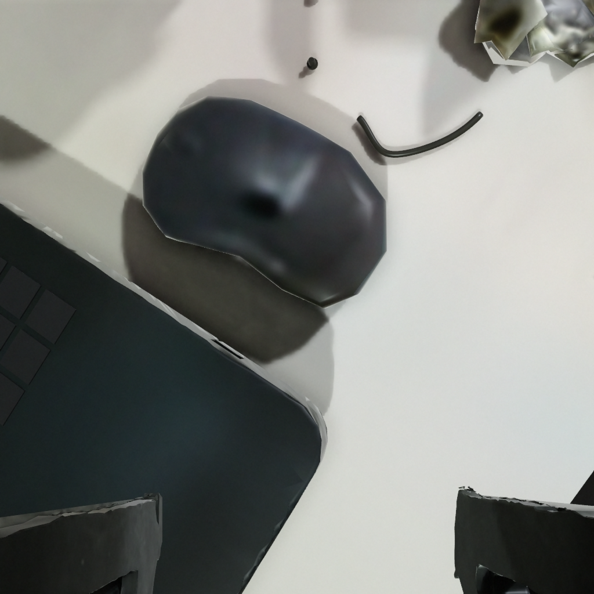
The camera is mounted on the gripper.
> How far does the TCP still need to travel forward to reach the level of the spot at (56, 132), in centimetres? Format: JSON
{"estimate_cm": 15.9}
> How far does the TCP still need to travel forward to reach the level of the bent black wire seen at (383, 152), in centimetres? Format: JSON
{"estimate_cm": 12.6}
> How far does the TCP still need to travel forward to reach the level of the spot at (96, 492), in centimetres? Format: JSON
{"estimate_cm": 8.9}
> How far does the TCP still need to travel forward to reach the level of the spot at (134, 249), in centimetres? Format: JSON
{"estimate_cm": 14.3}
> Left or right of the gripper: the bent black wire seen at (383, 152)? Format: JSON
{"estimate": "right"}
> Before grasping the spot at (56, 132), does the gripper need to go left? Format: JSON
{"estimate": true}
